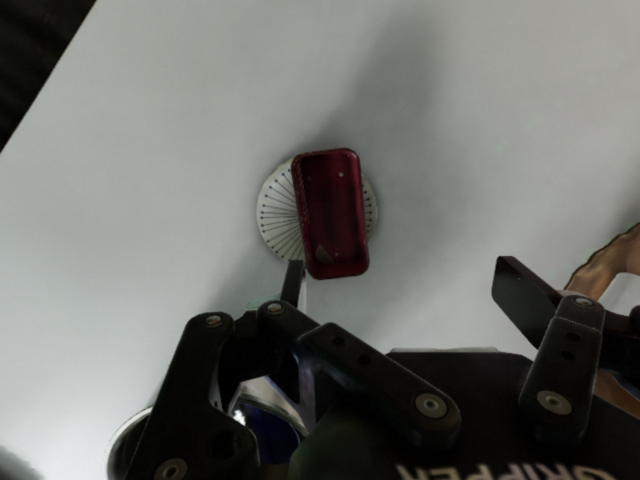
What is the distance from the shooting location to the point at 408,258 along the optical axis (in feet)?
1.076

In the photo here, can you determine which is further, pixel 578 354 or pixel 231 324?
pixel 231 324

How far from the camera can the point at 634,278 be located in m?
0.312

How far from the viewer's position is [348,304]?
0.345 metres

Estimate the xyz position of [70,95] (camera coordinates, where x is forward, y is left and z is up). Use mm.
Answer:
(273, 193, 112)

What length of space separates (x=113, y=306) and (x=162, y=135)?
174 millimetres

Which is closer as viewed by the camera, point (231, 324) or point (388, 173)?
point (231, 324)

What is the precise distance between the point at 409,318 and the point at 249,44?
28.1cm

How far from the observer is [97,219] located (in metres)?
0.310

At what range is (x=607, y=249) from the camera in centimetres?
27.5

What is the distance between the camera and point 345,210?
27.5 centimetres

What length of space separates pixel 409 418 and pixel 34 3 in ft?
1.982

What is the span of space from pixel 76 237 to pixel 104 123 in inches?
4.19

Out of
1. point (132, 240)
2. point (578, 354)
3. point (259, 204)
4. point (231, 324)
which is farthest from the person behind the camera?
point (132, 240)

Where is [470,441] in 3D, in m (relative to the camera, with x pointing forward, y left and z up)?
(0.071, -0.030, -0.040)

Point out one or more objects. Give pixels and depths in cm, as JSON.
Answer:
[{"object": "red trolley", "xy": [336, 226], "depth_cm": 27.9}]

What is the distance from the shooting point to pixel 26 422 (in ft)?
1.294

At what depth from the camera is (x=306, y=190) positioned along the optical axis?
0.269 m
